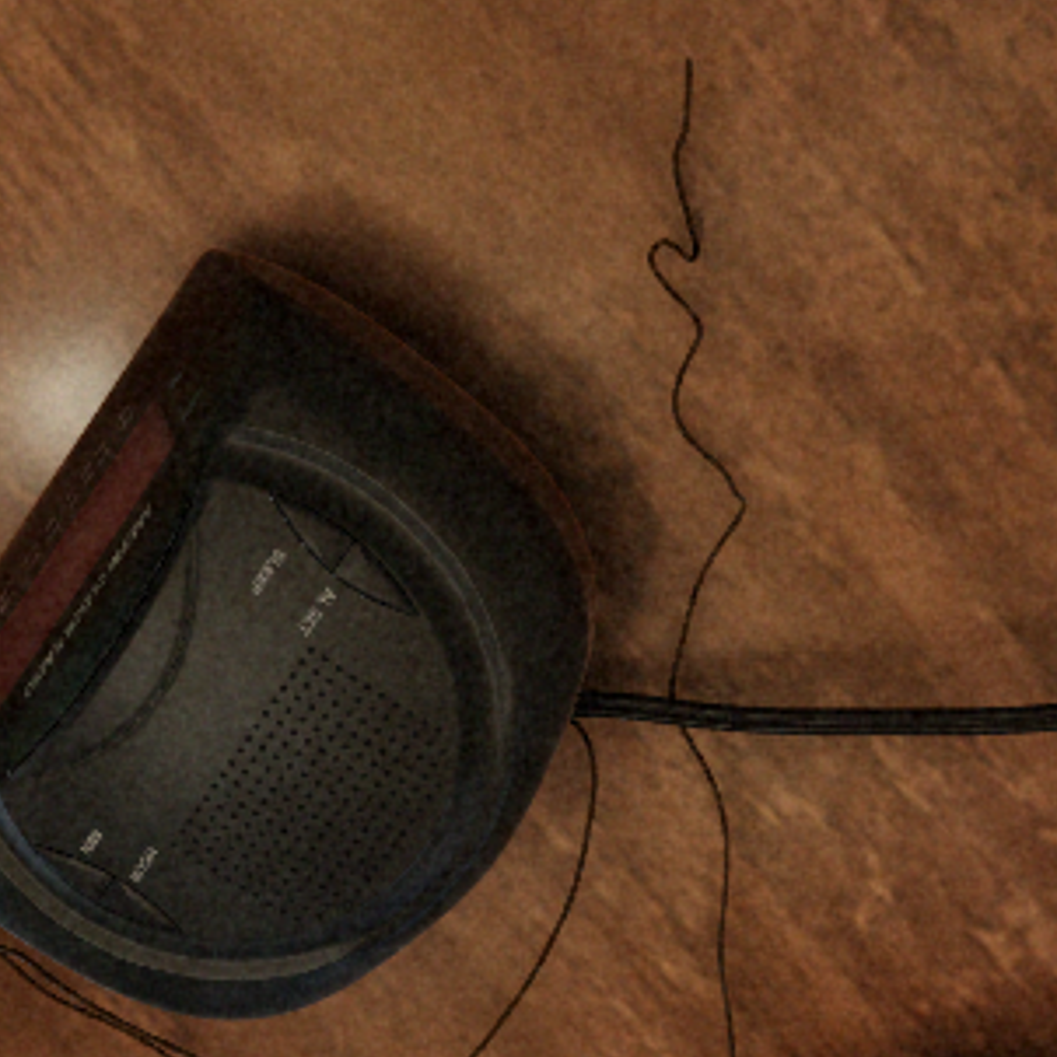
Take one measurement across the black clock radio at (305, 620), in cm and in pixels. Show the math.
True span: about 13.1 cm
Endpoints: (73, 972), (460, 388)
Span in the image = sqrt((460 - 73)^2 + (972 - 388)^2) = 701 px
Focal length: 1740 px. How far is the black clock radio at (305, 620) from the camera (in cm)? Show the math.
Distance from the camera = focal length * true span / span in the image = 1740 * 13.1 / 701 = 32.5 cm
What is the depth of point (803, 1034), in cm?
37.5
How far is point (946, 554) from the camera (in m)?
0.345
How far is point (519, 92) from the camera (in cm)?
32.4
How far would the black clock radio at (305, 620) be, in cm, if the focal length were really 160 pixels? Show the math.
Distance from the camera = focal length * true span / span in the image = 160 * 13.1 / 701 = 3.0 cm
